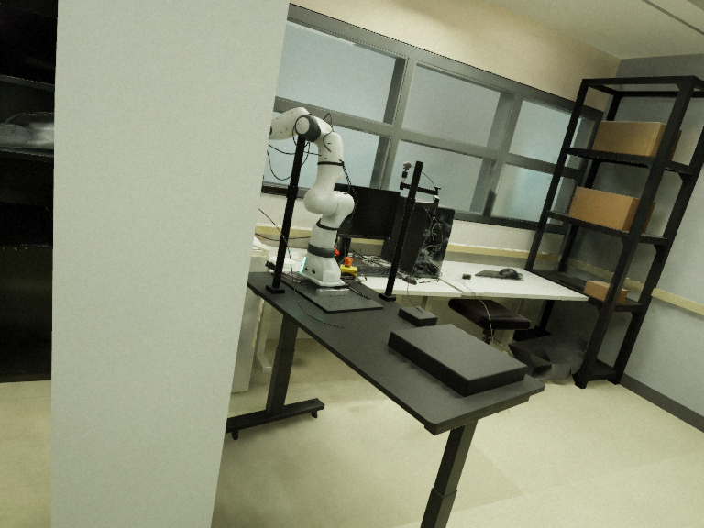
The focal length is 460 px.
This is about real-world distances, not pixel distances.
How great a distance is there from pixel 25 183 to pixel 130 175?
1783 mm

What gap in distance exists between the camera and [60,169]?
3.042 feet

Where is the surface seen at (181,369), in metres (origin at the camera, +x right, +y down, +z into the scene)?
(-0.431, 0.268, 1.172)

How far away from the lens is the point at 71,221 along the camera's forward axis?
96.3 centimetres

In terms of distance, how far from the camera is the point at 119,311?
1.06 meters

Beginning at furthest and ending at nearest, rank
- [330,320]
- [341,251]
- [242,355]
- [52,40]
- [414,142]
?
[414,142] > [341,251] > [242,355] > [52,40] > [330,320]

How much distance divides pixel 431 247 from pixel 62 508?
2.37 m

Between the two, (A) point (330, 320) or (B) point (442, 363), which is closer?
(B) point (442, 363)

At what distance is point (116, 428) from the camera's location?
3.758ft

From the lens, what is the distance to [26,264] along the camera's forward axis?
2.43 m

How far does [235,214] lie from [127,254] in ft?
0.83

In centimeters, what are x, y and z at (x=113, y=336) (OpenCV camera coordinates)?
(-55.4, 16.9, 107.3)

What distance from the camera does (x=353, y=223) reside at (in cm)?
295.0

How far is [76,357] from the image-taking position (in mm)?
1052

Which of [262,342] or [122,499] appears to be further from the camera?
[262,342]

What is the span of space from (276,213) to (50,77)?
4.617 ft

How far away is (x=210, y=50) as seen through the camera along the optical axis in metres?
0.98
